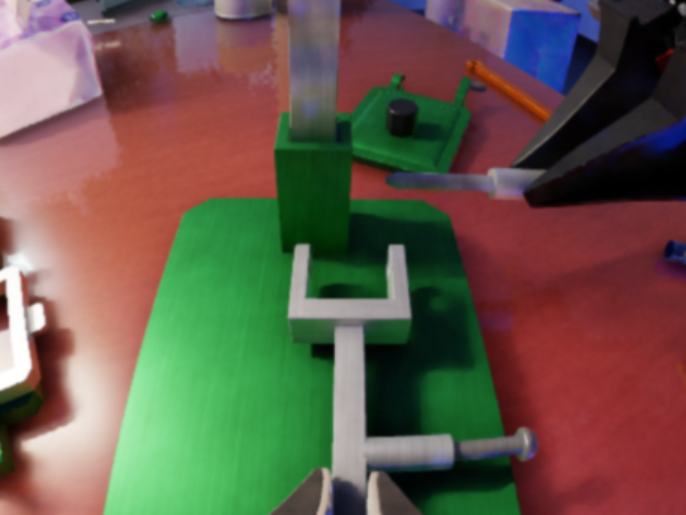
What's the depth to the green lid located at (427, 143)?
Roughly 9 inches

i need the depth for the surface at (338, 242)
Roughly 6 inches

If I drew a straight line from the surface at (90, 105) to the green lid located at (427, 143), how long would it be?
Roughly 9 inches

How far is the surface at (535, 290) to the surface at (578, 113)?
Roughly 3 inches

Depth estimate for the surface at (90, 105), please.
Roughly 11 inches

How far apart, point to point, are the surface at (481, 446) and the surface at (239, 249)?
Roughly 4 inches

